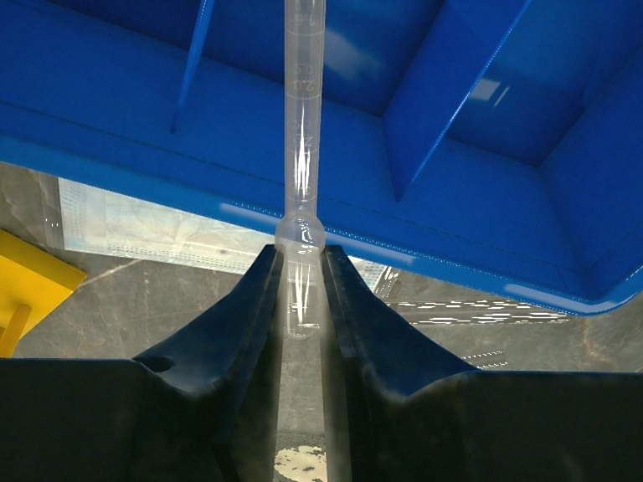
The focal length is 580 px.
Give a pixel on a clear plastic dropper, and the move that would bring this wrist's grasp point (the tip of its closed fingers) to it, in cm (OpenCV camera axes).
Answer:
[297,243], offset (0.0, 0.3, -0.9)

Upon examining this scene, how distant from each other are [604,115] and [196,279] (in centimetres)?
22.9

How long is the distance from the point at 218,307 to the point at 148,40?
16.5cm

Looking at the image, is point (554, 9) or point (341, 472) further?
point (554, 9)

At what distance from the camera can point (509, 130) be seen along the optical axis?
0.848 feet

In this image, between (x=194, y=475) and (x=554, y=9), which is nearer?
(x=194, y=475)

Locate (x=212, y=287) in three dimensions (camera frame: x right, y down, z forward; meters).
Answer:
(-0.065, 0.028, 0.345)

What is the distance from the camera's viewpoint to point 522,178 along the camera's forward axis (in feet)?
0.875

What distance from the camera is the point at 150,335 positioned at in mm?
381

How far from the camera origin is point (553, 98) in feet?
0.811

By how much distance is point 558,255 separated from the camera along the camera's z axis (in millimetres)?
228

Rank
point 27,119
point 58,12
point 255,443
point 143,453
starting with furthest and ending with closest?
point 58,12 → point 27,119 → point 255,443 → point 143,453

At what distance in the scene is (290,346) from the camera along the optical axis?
38.9 cm

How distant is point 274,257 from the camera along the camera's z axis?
13.1cm

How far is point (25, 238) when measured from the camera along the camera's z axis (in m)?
0.316

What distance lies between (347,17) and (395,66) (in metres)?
0.029

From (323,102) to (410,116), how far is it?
4.3cm

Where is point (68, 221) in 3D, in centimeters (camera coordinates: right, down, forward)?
(-13.0, -1.0, 29.5)
